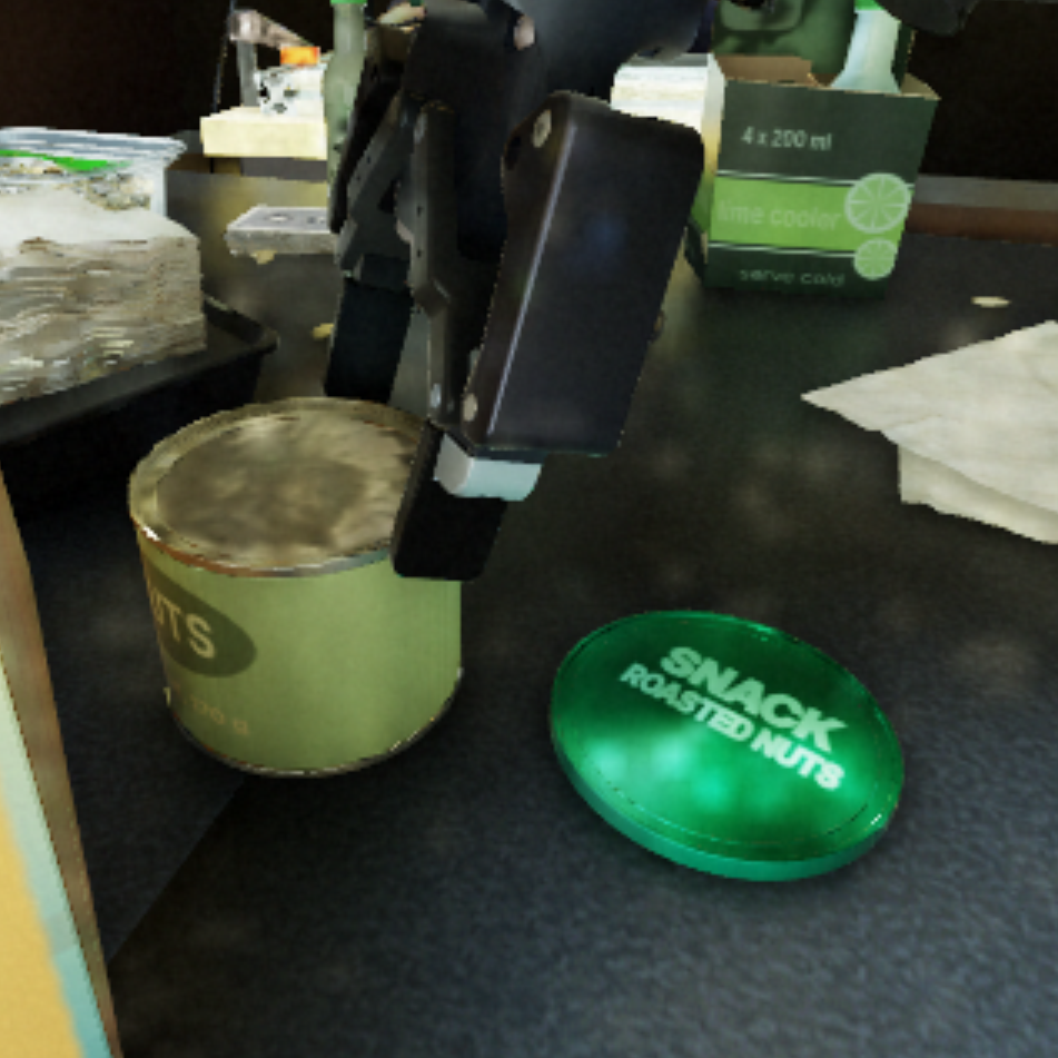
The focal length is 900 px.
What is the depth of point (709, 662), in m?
0.251
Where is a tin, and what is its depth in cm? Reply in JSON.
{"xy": [275, 629], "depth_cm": 20.1}
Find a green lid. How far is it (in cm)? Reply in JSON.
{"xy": [782, 782], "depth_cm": 21.4}
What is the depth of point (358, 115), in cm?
25.5
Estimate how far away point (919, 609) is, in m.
0.280
